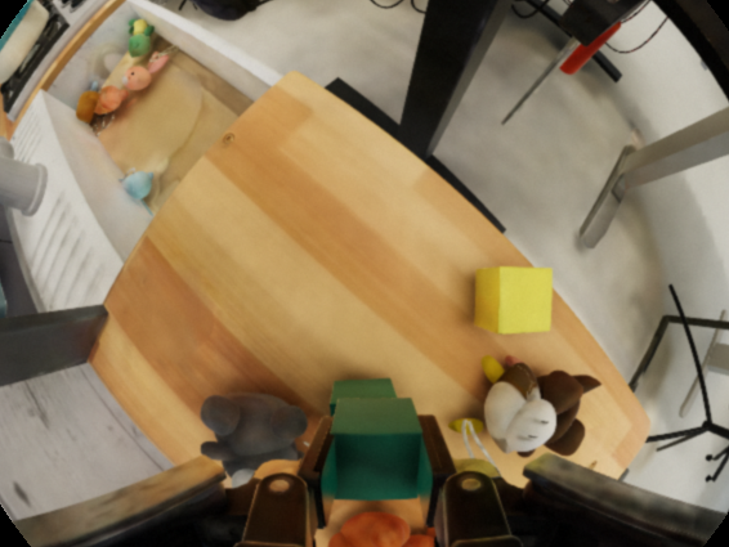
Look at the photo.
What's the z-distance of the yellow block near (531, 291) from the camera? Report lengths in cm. Depth: 12 cm.
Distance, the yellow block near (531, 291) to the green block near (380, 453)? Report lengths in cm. About 9 cm, straight-line.
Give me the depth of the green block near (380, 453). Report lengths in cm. It's 8 cm away.
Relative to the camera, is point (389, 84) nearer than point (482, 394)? No
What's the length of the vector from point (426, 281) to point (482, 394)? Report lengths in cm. That's roughly 7 cm.
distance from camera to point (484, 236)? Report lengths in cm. It's about 15 cm away.
